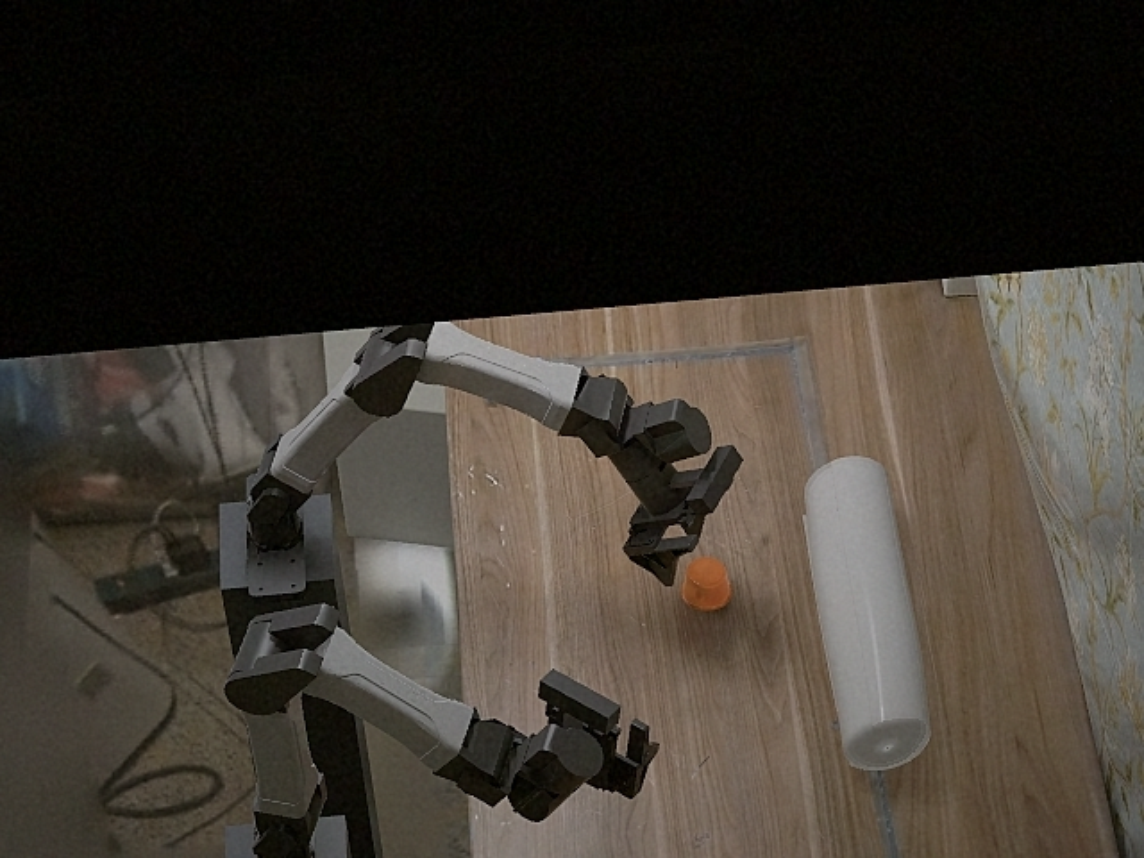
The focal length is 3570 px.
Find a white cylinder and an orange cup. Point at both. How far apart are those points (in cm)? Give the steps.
White cylinder: pixel (858, 522), depth ≈ 427.7 cm
Orange cup: pixel (714, 583), depth ≈ 430.8 cm
Offset across the image ≈ 18.8 cm
Depth offset = 430.8 − 427.7 = 3.1 cm
Distance = √(offset across the image² + depth offset²) = √(18.8² + 3.1²) = 19.1 cm
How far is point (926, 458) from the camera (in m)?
4.480
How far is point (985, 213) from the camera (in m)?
2.512
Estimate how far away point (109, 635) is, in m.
5.479
